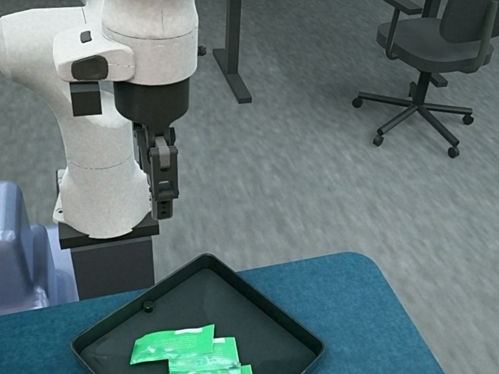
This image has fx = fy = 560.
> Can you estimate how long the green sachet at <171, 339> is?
11.7 centimetres
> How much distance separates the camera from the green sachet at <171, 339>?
84.1 centimetres
